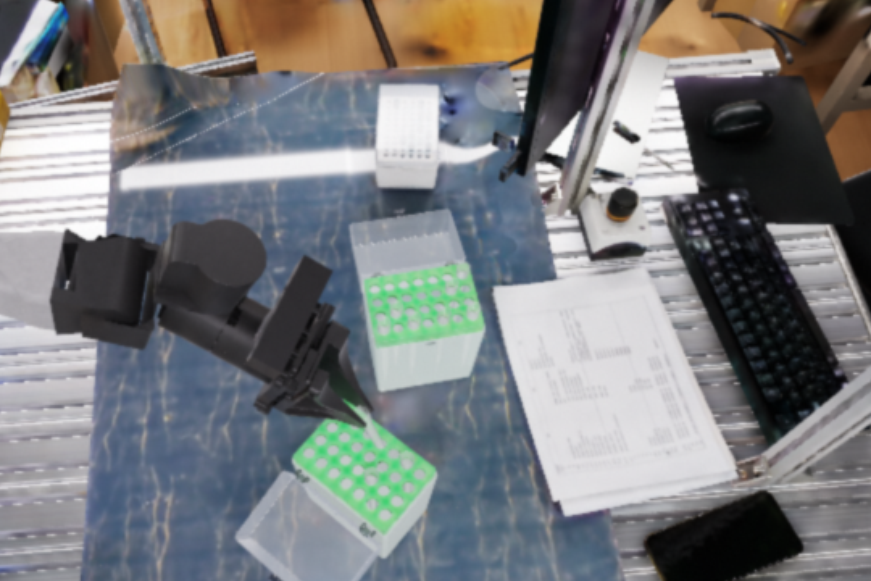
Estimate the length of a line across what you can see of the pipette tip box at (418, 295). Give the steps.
Real size ≈ 12.4 cm
Edge pixels: (364, 305), (474, 285)
Size in pixels = √((474 - 364)² + (305 - 285)²) = 112 px
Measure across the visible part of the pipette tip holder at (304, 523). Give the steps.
Real size ≈ 14.4 cm
Edge pixels: (288, 471), (388, 553)
Size in pixels = √((388 - 288)² + (553 - 471)²) = 129 px
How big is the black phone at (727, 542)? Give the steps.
Real size ≈ 16.3 cm
Edge pixels: (656, 571), (786, 519)
Size in pixels = √((786 - 656)² + (571 - 519)²) = 140 px
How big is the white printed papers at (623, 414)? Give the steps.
Real size ≈ 30.0 cm
Edge pixels: (581, 274), (649, 498)
Size in pixels = √((649 - 581)² + (498 - 274)²) = 234 px
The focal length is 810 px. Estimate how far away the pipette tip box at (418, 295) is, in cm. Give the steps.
Distance from the camera = focal length · real size / size in pixels = 810 · 12.4 / 112 = 89.7 cm
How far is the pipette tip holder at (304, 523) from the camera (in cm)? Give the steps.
Distance from the camera = focal length · real size / size in pixels = 810 · 14.4 / 129 = 90.4 cm
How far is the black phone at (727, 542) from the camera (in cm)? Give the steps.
Distance from the camera = focal length · real size / size in pixels = 810 · 16.3 / 140 = 94.3 cm
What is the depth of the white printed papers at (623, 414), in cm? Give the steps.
Distance from the camera = focal length · real size / size in pixels = 810 · 30.0 / 234 = 103.8 cm
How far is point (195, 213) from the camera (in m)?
1.127
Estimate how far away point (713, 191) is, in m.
1.105
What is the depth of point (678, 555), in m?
0.890
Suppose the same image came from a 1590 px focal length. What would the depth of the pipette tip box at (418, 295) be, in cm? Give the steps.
Distance from the camera = focal length · real size / size in pixels = 1590 · 12.4 / 112 = 176.0 cm
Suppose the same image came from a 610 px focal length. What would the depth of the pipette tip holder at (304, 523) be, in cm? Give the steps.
Distance from the camera = focal length · real size / size in pixels = 610 · 14.4 / 129 = 68.1 cm
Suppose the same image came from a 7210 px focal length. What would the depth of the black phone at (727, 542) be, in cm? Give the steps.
Distance from the camera = focal length · real size / size in pixels = 7210 · 16.3 / 140 = 839.5 cm
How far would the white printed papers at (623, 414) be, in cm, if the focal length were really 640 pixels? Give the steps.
Distance from the camera = focal length · real size / size in pixels = 640 · 30.0 / 234 = 82.1 cm
